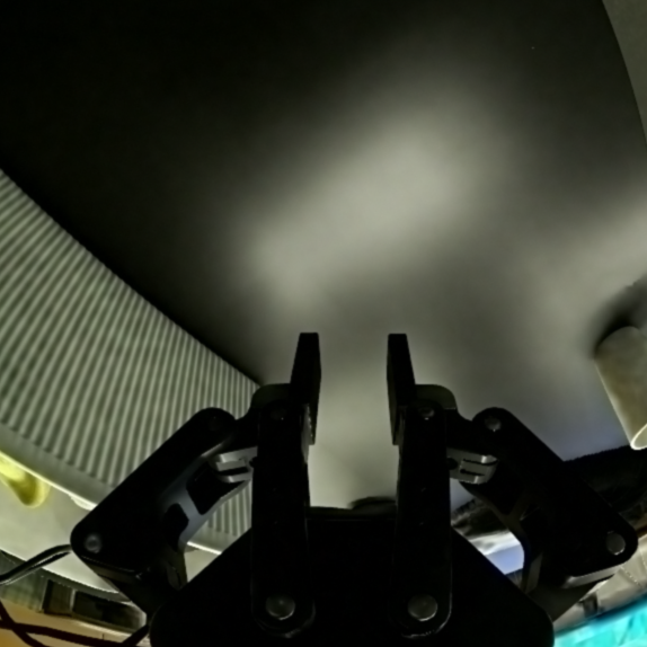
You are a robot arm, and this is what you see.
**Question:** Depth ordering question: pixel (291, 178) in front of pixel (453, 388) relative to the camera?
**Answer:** yes

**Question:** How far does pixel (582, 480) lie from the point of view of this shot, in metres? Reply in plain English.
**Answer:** Depth: 0.084 m.

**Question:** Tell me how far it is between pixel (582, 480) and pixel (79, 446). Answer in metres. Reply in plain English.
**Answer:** Around 0.207 m.

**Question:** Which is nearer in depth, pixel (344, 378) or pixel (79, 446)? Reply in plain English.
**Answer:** Pixel (79, 446) is closer.

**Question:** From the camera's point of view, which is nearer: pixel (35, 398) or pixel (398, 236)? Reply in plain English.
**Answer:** I'd say pixel (35, 398).

